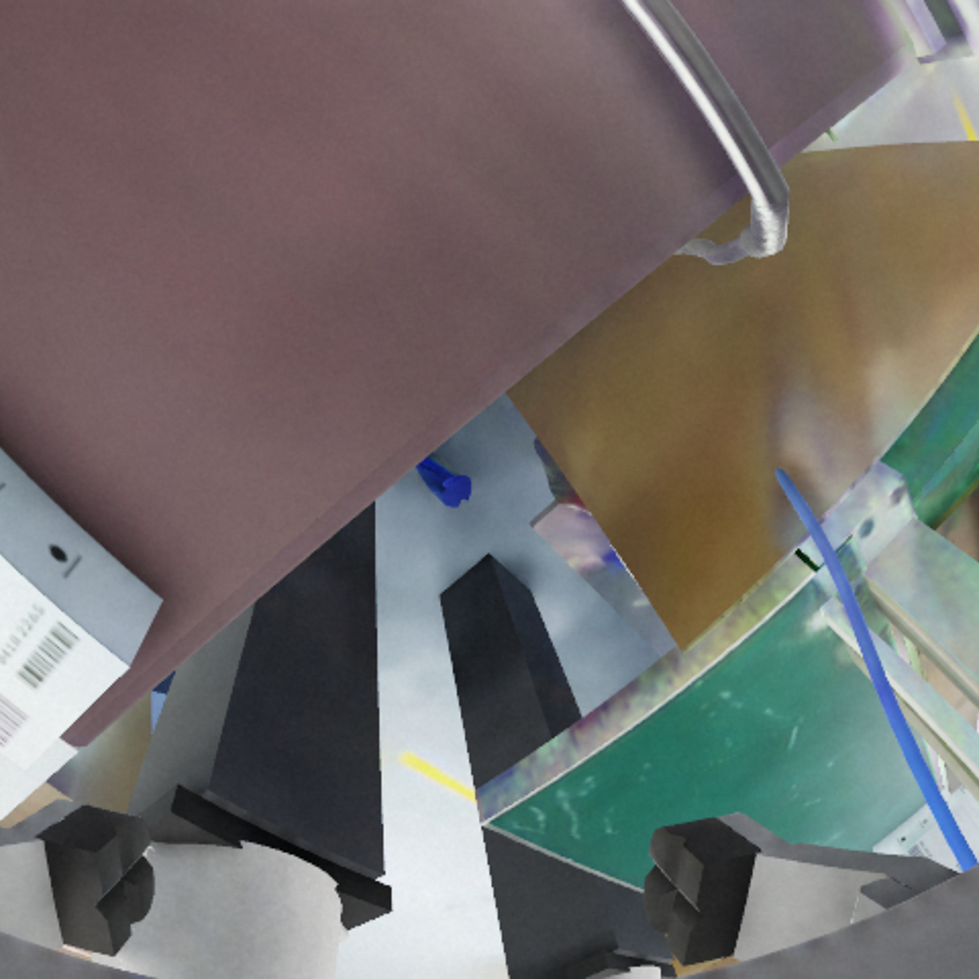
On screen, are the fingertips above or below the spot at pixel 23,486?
Below.
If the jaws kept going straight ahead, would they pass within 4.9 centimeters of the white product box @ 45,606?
No.
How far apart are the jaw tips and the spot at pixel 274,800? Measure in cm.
About 29.9 centimeters.
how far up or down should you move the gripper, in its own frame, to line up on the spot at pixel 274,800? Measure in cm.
10.0 centimeters down.
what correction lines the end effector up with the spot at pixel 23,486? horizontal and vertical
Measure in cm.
11.3 centimeters left, then 6.9 centimeters up.
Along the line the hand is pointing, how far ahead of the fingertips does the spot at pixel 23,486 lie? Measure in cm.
About 6.8 centimeters.
